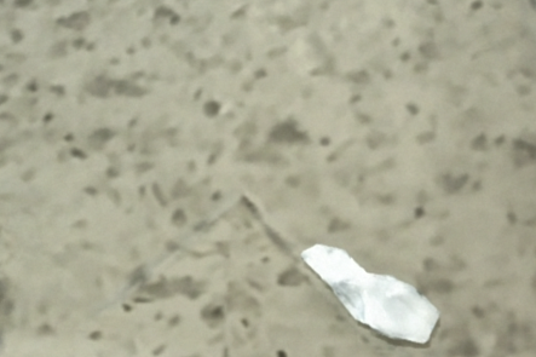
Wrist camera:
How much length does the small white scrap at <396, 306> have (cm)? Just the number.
2.4
